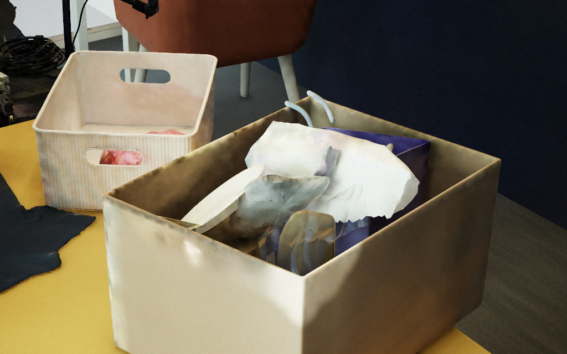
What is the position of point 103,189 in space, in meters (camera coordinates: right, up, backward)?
(-0.321, -0.023, -2.542)

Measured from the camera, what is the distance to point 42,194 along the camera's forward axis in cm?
262.6

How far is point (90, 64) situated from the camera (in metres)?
2.84

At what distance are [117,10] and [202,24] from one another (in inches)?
20.11

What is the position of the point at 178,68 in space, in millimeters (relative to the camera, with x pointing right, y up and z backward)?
(-208, 214, -2826)

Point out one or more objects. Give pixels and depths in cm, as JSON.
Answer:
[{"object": "clear plastic packaging", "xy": [307, 244], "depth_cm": 195.1}, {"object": "black cable coil", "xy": [41, 45], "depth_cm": 324.9}]

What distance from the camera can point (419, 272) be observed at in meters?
2.08

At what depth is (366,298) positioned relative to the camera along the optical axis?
198.1 centimetres

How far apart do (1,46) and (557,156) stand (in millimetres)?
1594

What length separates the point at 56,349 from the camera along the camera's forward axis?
7.125 ft

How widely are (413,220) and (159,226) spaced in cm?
35.7

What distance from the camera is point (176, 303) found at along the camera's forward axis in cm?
203.0

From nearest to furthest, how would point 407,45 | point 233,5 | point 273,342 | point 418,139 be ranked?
point 273,342
point 418,139
point 233,5
point 407,45

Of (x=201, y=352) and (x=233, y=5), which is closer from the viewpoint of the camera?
(x=201, y=352)

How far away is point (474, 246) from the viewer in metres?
2.18

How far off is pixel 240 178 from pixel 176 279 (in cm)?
21.1

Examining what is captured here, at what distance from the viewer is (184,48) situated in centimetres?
412.4

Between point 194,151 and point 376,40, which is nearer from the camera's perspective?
point 194,151
